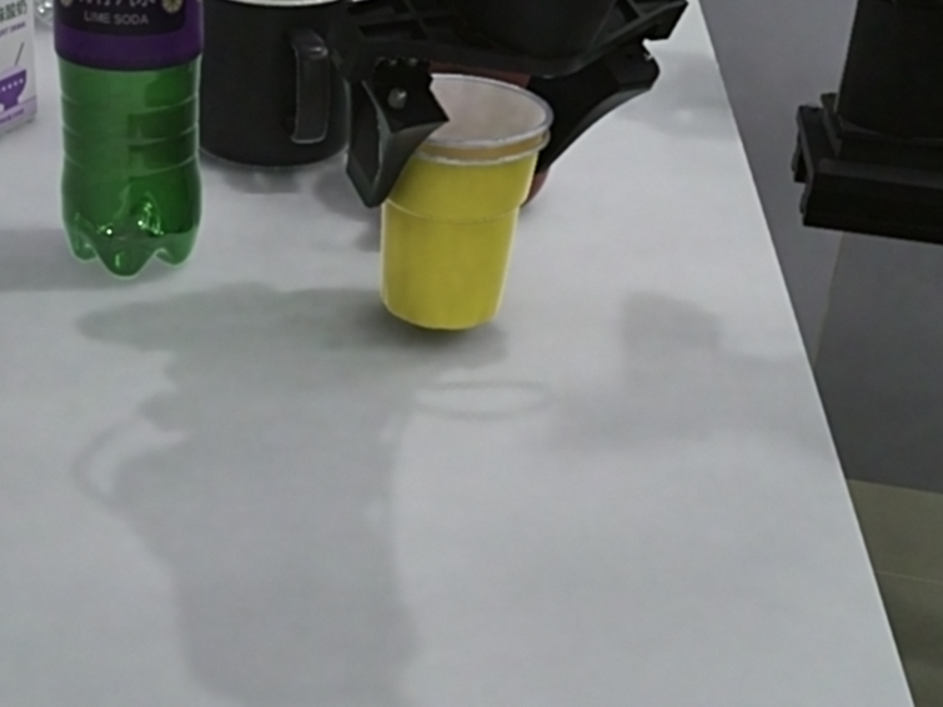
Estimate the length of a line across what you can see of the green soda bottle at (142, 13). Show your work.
True span ≈ 6.0 cm
Endpoints: (52, 13), (202, 13)
Apparent span = 202 − 52 = 150 px
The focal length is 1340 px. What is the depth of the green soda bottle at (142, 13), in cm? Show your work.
Distance from the camera = focal length × true span ÷ apparent span = 1340 × 6.0 ÷ 150 = 53.6 cm
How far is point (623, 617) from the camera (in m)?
0.41
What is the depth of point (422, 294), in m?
0.54
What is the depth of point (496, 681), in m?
0.39
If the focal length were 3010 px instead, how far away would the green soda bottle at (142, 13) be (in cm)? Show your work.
Distance from the camera = focal length × true span ÷ apparent span = 3010 × 6.0 ÷ 150 = 120.4 cm
